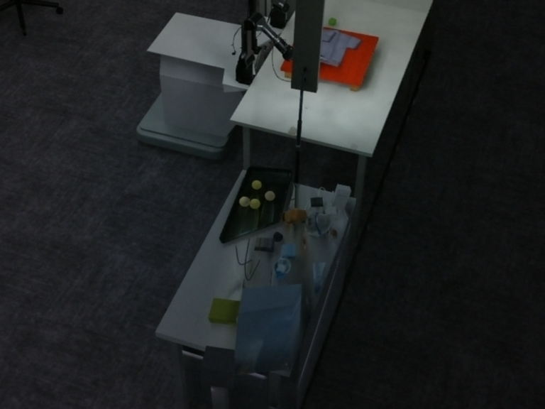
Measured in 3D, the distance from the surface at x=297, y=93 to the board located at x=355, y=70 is 1.1 ft.
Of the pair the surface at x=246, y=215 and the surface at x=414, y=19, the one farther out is the surface at x=414, y=19.
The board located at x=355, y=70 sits 14.9 ft from the camera.
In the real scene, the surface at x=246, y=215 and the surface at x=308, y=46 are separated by 2.8 ft, point to point.
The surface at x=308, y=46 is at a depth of 12.7 ft.
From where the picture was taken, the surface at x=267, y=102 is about 14.6 ft away.
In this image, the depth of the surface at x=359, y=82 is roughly 14.7 ft.
